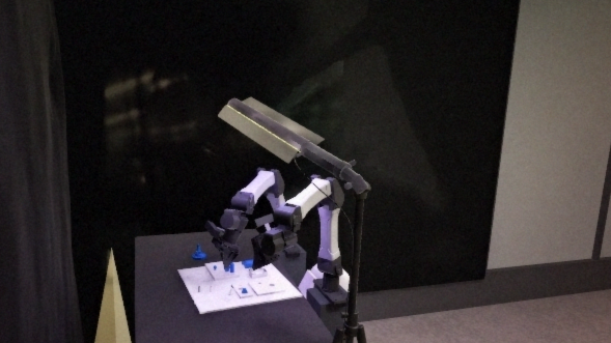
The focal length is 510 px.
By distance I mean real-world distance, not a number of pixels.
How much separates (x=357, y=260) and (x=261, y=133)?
47.9 centimetres

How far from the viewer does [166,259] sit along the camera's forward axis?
86.22 inches

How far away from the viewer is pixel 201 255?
2.213 m

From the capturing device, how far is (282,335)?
1.623 meters

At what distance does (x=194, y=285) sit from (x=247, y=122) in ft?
2.338

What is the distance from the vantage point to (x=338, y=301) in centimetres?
182.8

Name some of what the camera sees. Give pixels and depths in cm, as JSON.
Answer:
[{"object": "light stand", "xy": [256, 125], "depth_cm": 158.4}, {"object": "white task board", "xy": [269, 282], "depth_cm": 196.8}]

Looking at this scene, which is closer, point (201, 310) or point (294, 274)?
point (201, 310)

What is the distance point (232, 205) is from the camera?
1.911 metres

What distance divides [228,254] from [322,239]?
36.6 cm

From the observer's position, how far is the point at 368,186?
1.378 m

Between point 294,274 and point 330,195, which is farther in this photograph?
point 294,274

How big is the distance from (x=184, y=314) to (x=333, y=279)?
21.49 inches

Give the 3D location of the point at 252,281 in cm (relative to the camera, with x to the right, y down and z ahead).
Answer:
(-20.7, 43.0, 199.2)

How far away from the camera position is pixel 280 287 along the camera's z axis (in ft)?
6.322

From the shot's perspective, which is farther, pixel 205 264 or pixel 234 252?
pixel 205 264

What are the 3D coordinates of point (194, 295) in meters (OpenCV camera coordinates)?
(-0.403, 0.452, 1.850)

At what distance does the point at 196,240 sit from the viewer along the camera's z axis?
7.965ft
